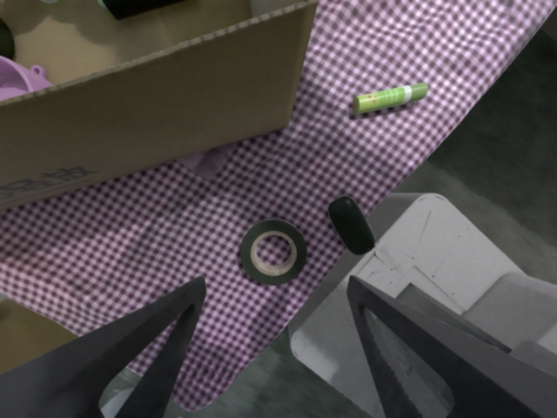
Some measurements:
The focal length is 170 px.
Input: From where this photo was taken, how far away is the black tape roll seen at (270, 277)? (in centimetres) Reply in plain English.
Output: The range from the camera to the black tape roll seen at (270, 277) is 16.4 centimetres.
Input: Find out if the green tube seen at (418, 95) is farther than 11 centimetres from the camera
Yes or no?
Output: Yes
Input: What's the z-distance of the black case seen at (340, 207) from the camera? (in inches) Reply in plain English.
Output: Seen from the camera, the black case seen at (340, 207) lies at a depth of 6.3 inches.
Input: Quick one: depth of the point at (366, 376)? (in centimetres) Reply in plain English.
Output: From the viewpoint of this photo, the point at (366, 376) is 41.5 centimetres away.
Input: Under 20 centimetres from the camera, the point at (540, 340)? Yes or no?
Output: No
